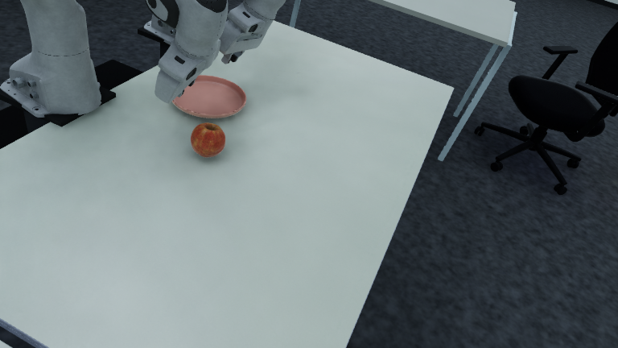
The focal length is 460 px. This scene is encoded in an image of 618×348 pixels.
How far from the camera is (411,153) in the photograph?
4.000 ft

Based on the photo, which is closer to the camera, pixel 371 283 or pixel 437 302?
pixel 371 283

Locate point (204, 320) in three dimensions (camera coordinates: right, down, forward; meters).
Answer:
(-0.165, 0.231, 0.727)

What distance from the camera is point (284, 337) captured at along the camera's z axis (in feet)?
2.402

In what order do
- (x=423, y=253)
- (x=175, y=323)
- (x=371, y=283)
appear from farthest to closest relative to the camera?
(x=423, y=253) → (x=371, y=283) → (x=175, y=323)

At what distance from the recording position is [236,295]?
0.774 metres

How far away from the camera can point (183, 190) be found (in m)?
0.941

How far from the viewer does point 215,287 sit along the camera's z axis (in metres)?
0.778

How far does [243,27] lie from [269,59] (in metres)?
0.369

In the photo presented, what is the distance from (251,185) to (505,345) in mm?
1312

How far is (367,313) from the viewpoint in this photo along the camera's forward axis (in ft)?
5.684

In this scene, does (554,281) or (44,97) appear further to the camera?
(554,281)

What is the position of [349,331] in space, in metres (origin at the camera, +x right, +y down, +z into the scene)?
(0.068, 0.262, 0.764)

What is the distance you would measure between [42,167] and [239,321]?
0.516 metres

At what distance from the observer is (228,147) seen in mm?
1080

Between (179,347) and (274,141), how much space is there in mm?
576

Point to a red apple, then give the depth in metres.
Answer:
(205,139), 0.988 metres

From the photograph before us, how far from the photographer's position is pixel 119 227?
83.5 cm
